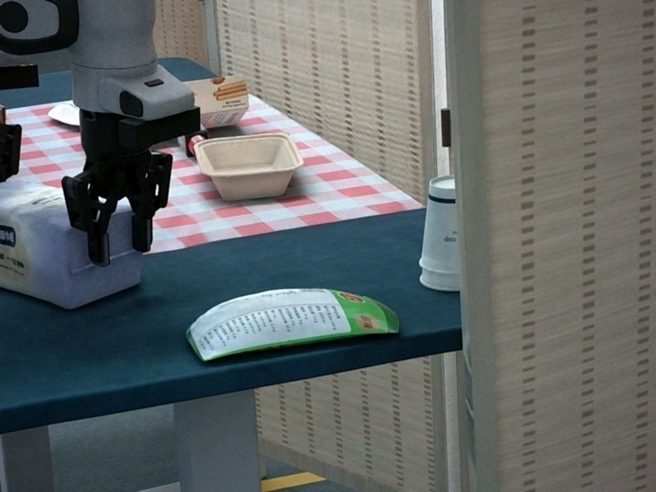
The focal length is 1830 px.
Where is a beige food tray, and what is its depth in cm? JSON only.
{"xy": [220, 160], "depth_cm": 241.5}
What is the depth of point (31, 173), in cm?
245.7
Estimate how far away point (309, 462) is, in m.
3.125
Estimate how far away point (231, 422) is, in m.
1.970
